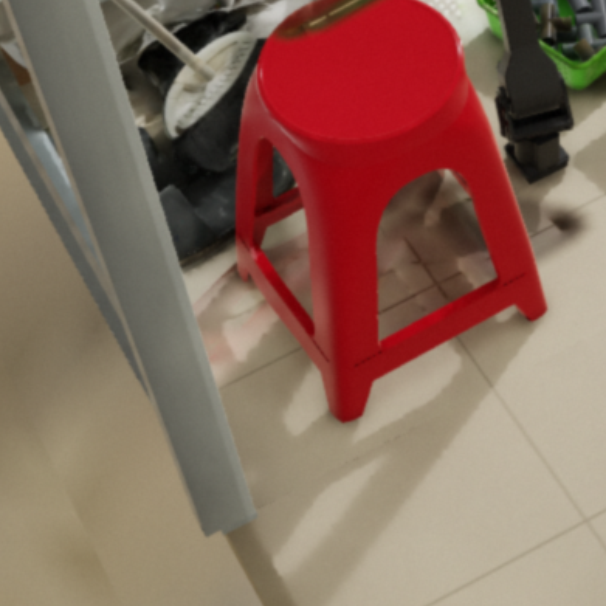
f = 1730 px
Seen from the camera, the red plastic stool located at (400, 61) lies at a depth of 1.88 m.
Seen from the camera, point (439, 118) lies at a depth of 1.84 m.
Seen from the camera, point (478, 504) lies at a depth of 2.05 m.
Seen from the camera, point (220, 299) lies at a depth of 2.26 m.
